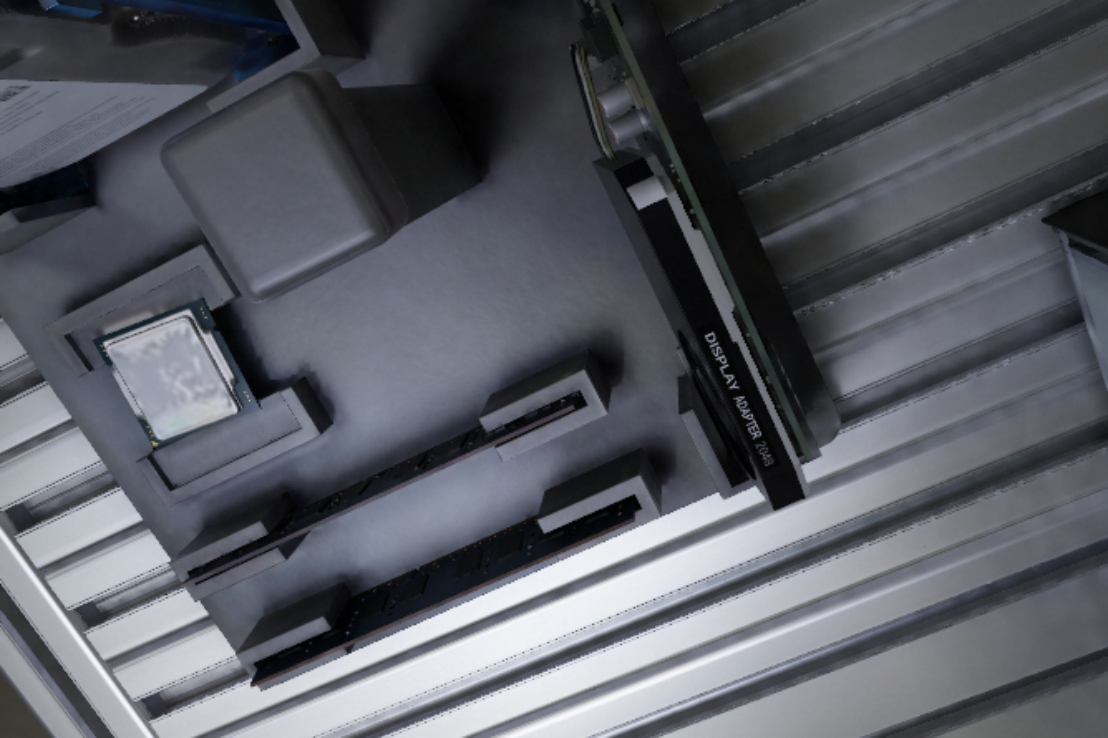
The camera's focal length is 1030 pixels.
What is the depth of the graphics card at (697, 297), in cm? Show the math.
Physical size ≈ 12.8 cm
Edges: (578, 27), (789, 503)
Size in the image = √((789 - 578)² + (503 - 27)²) = 521 px
Depth = focal length × physical size / size in the image = 1030 × 12.8 / 521 = 25.3 cm
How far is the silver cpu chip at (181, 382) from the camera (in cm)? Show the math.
Physical size ≈ 3.7 cm
Edges: (147, 318), (206, 429)
Size in the image = √((206 - 147)² + (429 - 318)²) = 126 px
Depth = focal length × physical size / size in the image = 1030 × 3.7 / 126 = 30.2 cm
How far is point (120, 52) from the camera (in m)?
0.215
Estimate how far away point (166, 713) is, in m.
0.373
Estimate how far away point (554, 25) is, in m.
0.285
